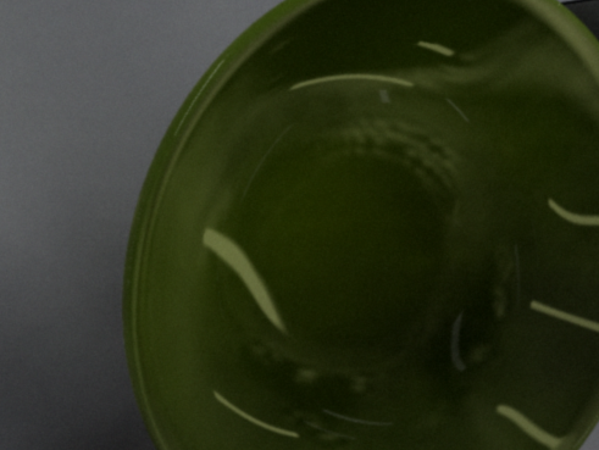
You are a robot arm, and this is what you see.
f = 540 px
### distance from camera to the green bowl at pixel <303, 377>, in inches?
It's 6.5 in away.

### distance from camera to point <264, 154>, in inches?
It's 5.8 in away.

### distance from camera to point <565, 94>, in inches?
It's 6.0 in away.

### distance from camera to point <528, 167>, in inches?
It's 6.7 in away.

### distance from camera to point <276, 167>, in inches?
It's 6.0 in away.

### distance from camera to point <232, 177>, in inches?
It's 5.6 in away.

